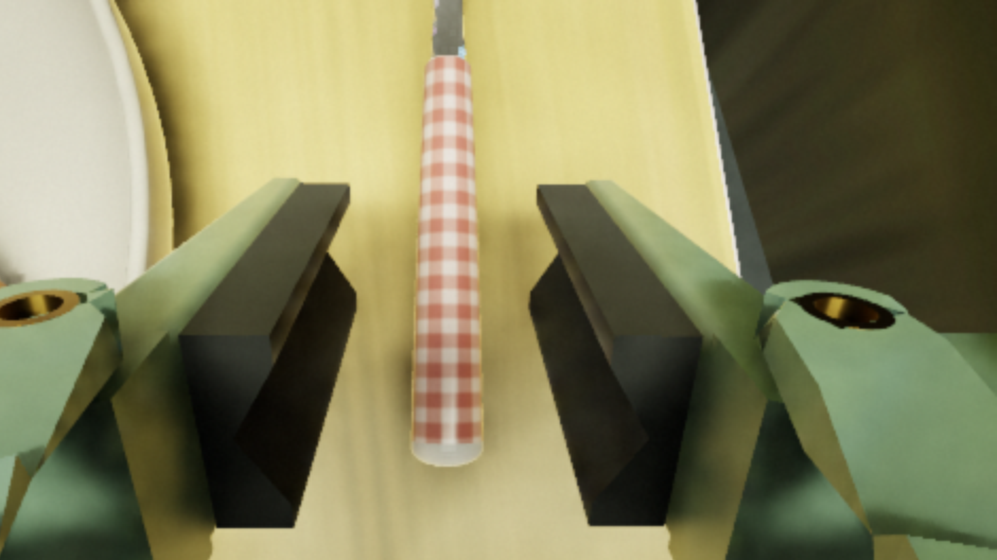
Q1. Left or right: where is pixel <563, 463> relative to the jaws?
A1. Easy: right.

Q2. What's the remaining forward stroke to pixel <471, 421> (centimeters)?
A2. Around 1.3 cm to go.

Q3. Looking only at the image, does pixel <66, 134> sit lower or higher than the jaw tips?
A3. In the image, pixel <66, 134> appears higher than the jaw tips.

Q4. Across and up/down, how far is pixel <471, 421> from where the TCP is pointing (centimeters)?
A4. Correction is 0.6 cm right and 4.3 cm down.

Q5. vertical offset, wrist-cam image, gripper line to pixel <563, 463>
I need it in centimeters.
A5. 5.9 cm down in the wrist view.

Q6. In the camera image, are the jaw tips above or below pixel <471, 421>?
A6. In the camera image, the jaw tips are above pixel <471, 421>.

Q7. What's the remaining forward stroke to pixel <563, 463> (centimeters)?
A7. Around 2.0 cm forward.

